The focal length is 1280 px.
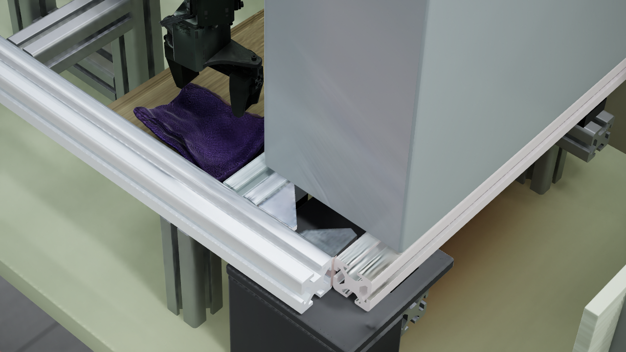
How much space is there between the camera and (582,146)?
123.2cm

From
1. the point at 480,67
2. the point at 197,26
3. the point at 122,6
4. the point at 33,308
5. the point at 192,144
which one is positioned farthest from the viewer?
the point at 33,308

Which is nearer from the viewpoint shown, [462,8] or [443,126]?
[462,8]

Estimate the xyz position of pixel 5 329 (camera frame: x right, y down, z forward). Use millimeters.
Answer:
(-502, 251, 2094)

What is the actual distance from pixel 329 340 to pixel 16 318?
3.968ft

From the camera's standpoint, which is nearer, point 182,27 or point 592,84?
point 182,27

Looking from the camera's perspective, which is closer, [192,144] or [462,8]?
[462,8]

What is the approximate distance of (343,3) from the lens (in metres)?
0.904

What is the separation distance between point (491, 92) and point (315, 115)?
138 mm

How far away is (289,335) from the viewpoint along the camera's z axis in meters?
1.054

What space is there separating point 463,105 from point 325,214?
19.4 cm

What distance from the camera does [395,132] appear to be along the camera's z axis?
94.2 centimetres

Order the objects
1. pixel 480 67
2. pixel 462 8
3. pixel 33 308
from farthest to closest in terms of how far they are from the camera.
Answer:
pixel 33 308, pixel 480 67, pixel 462 8

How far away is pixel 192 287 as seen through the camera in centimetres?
113.2

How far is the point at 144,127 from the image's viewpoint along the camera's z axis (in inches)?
46.21

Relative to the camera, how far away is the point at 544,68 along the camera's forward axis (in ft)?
3.471

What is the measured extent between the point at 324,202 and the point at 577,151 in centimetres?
30.7

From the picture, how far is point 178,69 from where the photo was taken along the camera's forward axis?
1114 millimetres

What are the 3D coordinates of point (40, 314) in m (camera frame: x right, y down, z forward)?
(-0.450, 0.229, 2.118)

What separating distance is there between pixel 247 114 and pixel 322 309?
8.55 inches

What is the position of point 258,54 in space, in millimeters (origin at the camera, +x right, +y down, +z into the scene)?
(-53, -119, 1253)

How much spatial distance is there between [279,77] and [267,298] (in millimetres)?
182

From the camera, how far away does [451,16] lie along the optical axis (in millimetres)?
879
